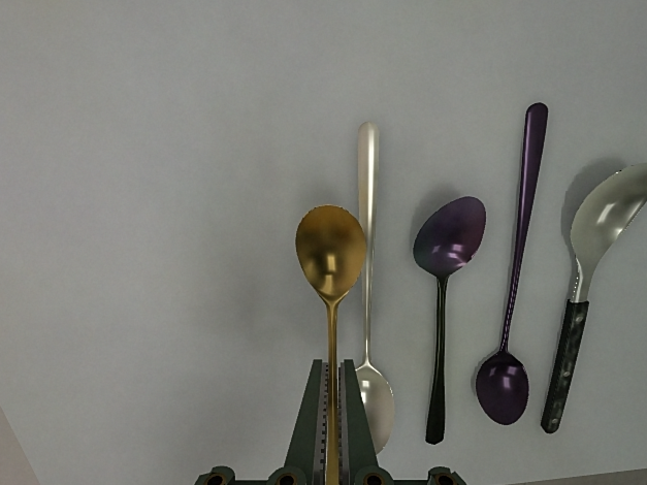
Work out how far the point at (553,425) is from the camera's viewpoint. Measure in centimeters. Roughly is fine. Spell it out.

twenty-four centimetres

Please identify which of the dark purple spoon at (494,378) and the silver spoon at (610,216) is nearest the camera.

the silver spoon

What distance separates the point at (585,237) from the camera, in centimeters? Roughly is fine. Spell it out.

nineteen centimetres

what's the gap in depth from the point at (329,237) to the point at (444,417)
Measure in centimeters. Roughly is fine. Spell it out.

ten centimetres

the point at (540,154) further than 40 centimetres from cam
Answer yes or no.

no

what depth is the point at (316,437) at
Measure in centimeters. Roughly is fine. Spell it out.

twelve centimetres

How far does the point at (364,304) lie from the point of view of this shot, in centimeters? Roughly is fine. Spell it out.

twenty centimetres

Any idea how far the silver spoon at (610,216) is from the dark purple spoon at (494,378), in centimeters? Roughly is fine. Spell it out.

thirteen centimetres

